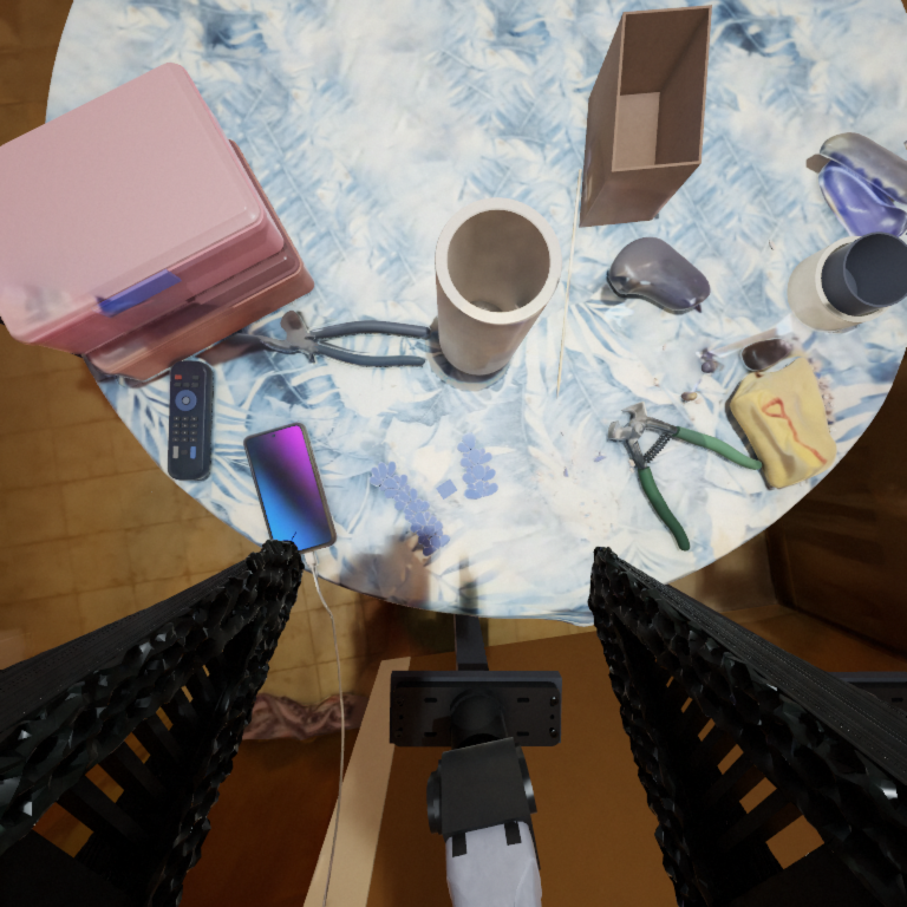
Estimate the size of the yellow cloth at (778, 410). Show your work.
Physical size ≈ 13.8 cm
Edges: (766, 372), (802, 480)
Size in the image = √((802 - 766)² + (480 - 372)²) = 114 px
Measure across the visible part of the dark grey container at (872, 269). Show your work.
Physical size ≈ 9.0 cm
Edges: (856, 239), (876, 309)
Size in the image = √((876 - 856)² + (309 - 239)²) = 73 px
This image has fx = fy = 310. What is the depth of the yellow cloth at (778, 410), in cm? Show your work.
Depth = focal length · physical size / size in the image = 310 · 13.8 / 114 = 37.5 cm
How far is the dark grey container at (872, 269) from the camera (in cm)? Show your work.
Depth = focal length · physical size / size in the image = 310 · 9.0 / 73 = 38.2 cm
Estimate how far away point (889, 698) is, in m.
0.385
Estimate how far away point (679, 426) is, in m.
0.395
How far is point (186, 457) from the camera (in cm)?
37.9
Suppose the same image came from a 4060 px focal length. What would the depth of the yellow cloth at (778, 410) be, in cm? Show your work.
Depth = focal length · physical size / size in the image = 4060 · 13.8 / 114 = 491.5 cm
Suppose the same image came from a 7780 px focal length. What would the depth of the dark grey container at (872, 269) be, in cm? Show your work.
Depth = focal length · physical size / size in the image = 7780 · 9.0 / 73 = 959.2 cm
